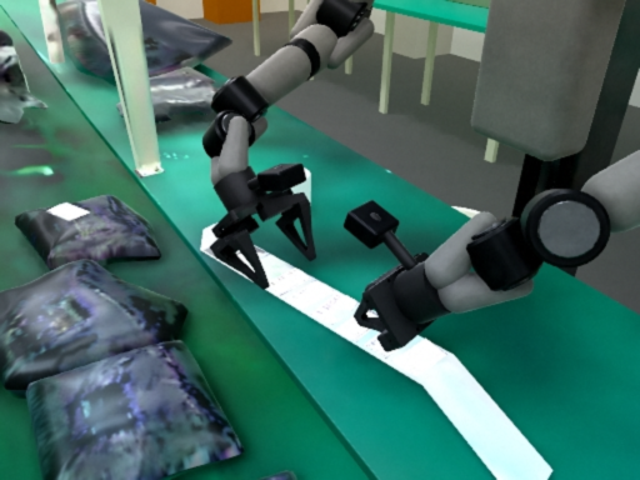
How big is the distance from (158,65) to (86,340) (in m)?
1.069

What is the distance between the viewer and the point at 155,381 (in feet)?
1.736

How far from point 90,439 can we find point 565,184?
798 millimetres

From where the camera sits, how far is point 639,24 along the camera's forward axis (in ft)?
2.634

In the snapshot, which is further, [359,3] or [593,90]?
[359,3]

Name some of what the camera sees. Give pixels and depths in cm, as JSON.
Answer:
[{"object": "white label backing strip", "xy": [478, 424], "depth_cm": 51.7}, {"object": "packet", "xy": [51, 233], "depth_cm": 75.9}]

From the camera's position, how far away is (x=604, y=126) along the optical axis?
87.7cm

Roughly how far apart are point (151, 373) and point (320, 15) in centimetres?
62.6

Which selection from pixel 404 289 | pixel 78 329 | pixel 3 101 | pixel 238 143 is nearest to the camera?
pixel 404 289

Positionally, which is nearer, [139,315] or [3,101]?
[139,315]

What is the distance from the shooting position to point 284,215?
74.0 centimetres

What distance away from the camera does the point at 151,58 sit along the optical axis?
57.25 inches

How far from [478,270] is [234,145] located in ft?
1.141

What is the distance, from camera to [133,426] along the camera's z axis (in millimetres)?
476

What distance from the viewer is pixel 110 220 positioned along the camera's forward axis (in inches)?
31.10

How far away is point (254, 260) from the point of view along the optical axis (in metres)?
0.657

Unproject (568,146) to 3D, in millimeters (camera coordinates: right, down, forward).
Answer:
(360, -135, 787)

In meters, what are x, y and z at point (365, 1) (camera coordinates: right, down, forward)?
(0.073, -0.382, 0.871)
